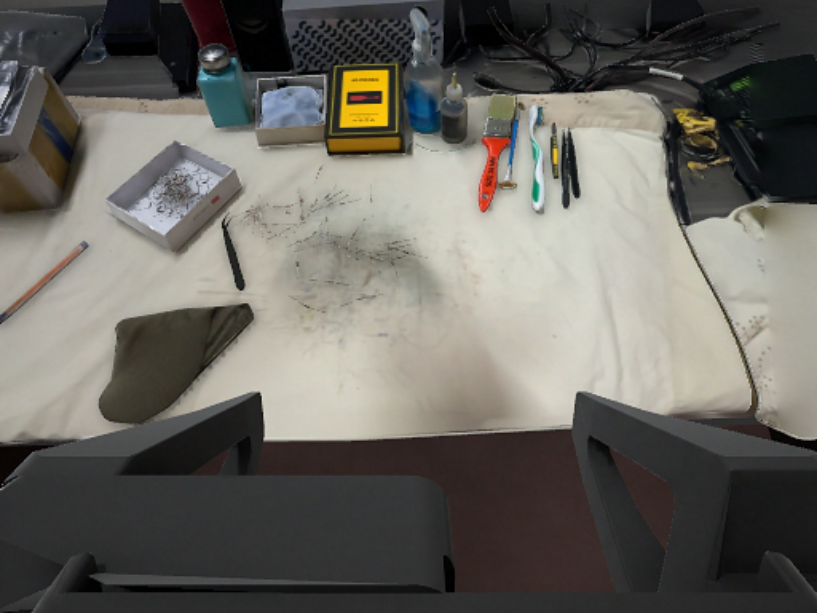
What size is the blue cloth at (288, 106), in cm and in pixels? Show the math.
Physical size ≈ 8.2 cm
Endpoints: (261, 106), (318, 106)
Size in pixels = 318 - 261 = 57 px
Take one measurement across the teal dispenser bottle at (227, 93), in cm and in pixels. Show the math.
Physical size ≈ 5.9 cm
Endpoints: (204, 101), (245, 87)
Size in pixels = sqrt((245 - 204)^2 + (101 - 87)^2) = 43 px
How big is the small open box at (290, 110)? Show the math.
Physical size ≈ 10.1 cm
Endpoints: (255, 110), (325, 110)
Size in pixels = 325 - 255 = 70 px
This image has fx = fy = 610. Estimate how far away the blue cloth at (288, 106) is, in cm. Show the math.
Depth = focal length * physical size / size in pixels = 610 * 8.2 / 57 = 87.8 cm
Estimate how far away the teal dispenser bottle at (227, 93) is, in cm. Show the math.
Depth = focal length * physical size / size in pixels = 610 * 5.9 / 43 = 83.7 cm
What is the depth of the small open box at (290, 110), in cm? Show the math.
Depth = focal length * physical size / size in pixels = 610 * 10.1 / 70 = 88.0 cm
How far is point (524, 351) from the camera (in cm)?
69.9
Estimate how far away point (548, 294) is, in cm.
73.5
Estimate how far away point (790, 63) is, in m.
0.887
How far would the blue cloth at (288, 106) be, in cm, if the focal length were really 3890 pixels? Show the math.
Depth = focal length * physical size / size in pixels = 3890 * 8.2 / 57 = 559.6 cm
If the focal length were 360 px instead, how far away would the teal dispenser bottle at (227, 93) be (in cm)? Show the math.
Depth = focal length * physical size / size in pixels = 360 * 5.9 / 43 = 49.4 cm
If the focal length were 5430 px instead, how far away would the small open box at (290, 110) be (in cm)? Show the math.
Depth = focal length * physical size / size in pixels = 5430 * 10.1 / 70 = 783.5 cm
